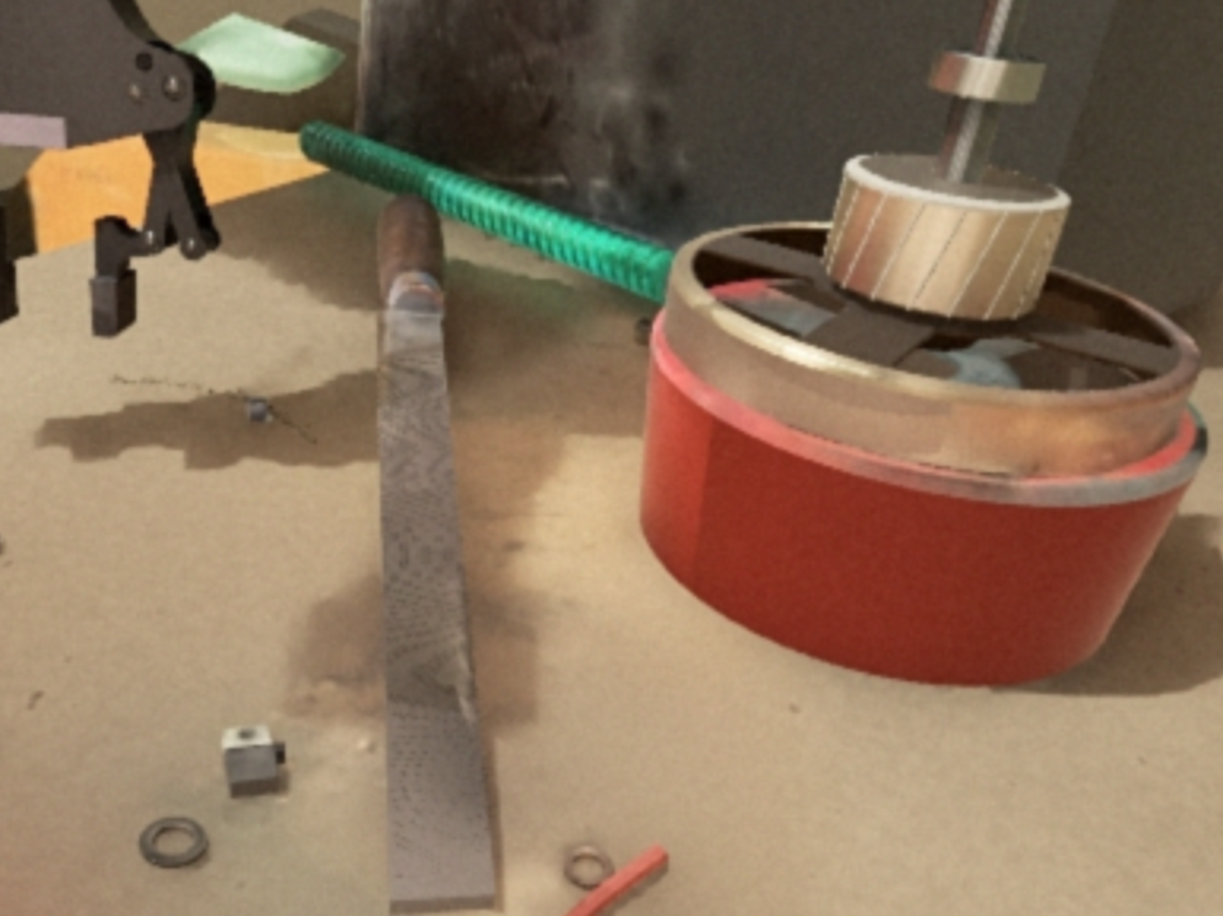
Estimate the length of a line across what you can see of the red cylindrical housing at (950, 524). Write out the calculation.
Actual span ≈ 12.9 cm
Edges: (641, 469), (1148, 560)
Span in pixels = √((1148 - 641)² + (560 - 469)²) = 515 px
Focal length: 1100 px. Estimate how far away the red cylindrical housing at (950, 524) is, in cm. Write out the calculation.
Distance from the camera = focal length · actual span / span in pixels = 1100 · 12.9 / 515 = 27.6 cm
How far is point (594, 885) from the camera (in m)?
0.213
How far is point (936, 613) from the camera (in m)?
0.268
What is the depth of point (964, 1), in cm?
43.3
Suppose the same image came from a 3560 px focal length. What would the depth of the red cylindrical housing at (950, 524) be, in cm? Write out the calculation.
Distance from the camera = focal length · actual span / span in pixels = 3560 · 12.9 / 515 = 89.2 cm
